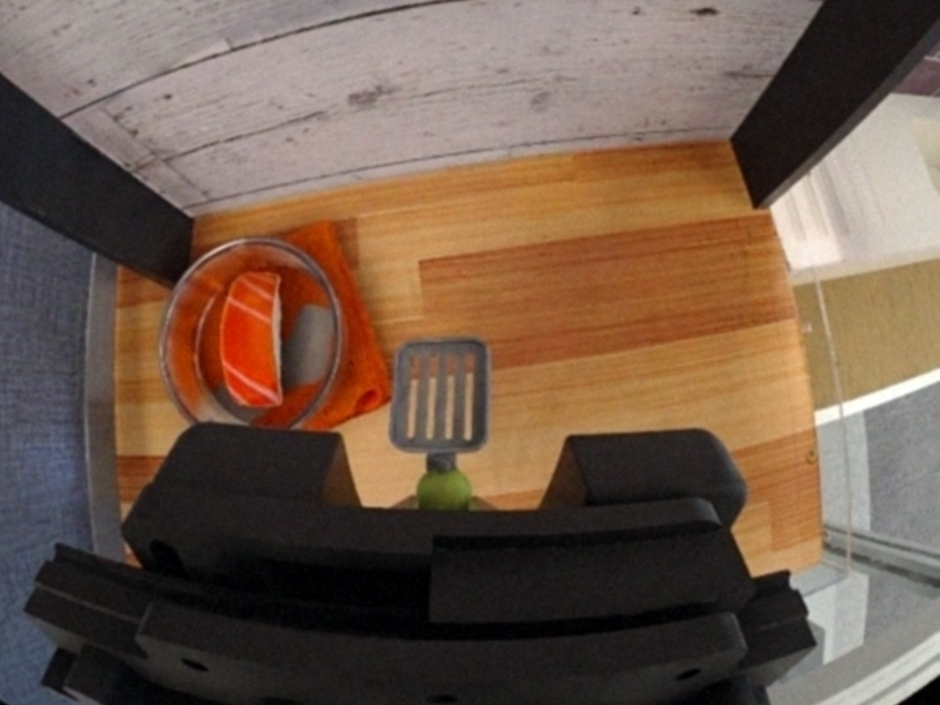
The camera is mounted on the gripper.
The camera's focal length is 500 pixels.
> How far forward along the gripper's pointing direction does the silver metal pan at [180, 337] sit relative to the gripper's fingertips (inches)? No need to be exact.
approx. 4 in
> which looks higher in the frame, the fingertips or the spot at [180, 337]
the spot at [180, 337]
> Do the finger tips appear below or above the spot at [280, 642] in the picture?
above
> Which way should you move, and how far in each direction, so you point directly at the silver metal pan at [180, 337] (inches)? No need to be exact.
left by 5 in, up by 0 in
